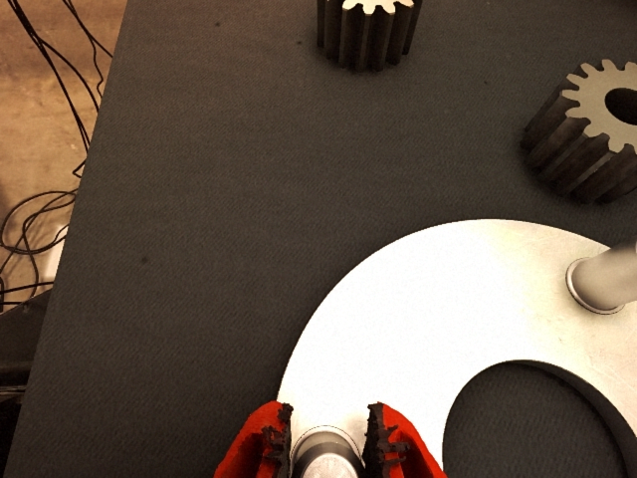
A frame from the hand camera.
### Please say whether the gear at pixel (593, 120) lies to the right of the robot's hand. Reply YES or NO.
YES

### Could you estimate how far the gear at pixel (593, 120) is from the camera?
around 11.1 centimetres

